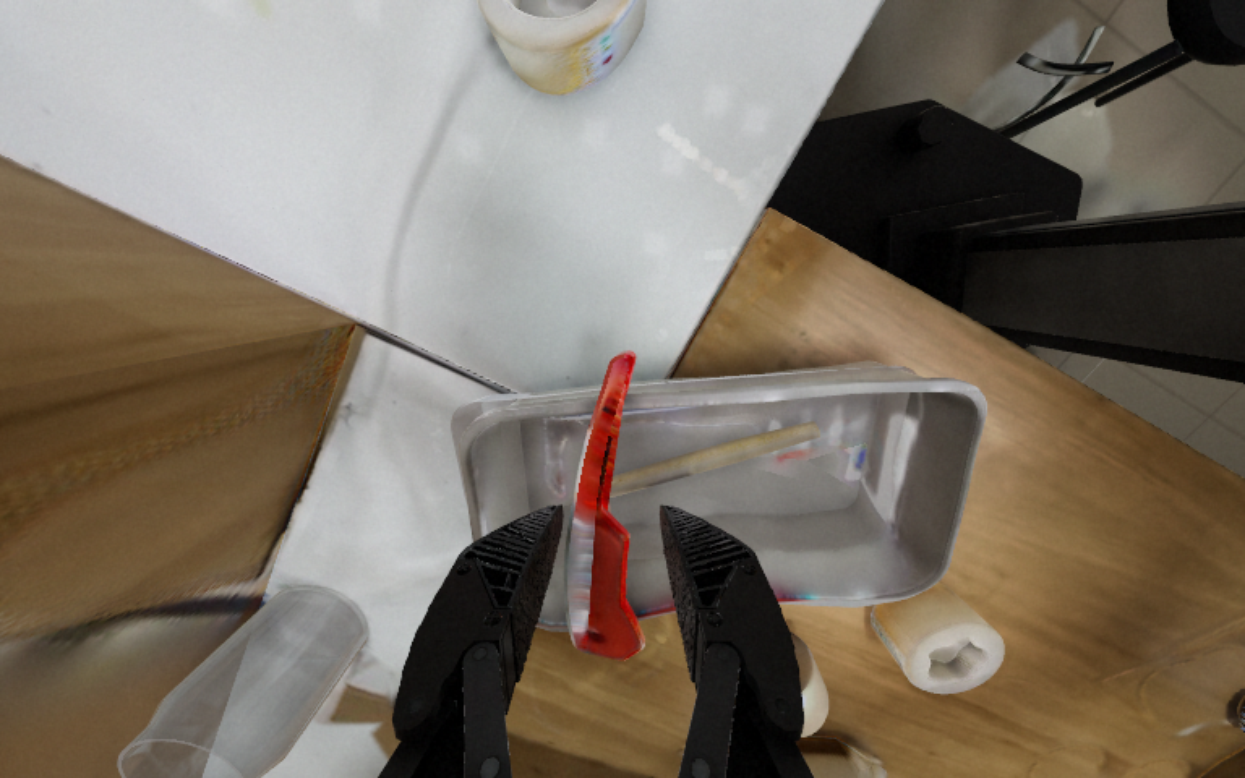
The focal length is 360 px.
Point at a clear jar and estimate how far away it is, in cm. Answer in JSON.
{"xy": [263, 678], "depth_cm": 22.1}
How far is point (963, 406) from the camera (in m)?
0.177
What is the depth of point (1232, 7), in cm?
47.2
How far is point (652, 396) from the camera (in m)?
0.169
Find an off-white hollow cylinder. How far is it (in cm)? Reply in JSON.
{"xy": [963, 644], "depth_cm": 26.7}
